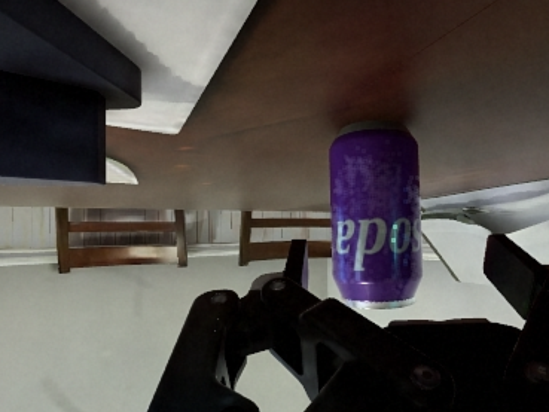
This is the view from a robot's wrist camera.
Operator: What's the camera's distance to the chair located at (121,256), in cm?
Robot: Approx. 137.7 centimetres.
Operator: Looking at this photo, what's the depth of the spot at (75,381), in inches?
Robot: Approx. 53.8 inches.
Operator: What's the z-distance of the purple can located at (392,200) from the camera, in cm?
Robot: Approx. 19.9 centimetres.
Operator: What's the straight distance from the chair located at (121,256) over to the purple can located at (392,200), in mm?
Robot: Approx. 1352 millimetres.
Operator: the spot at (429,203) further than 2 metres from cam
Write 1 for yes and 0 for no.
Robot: 0
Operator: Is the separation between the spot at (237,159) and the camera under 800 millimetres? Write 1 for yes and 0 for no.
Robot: 1
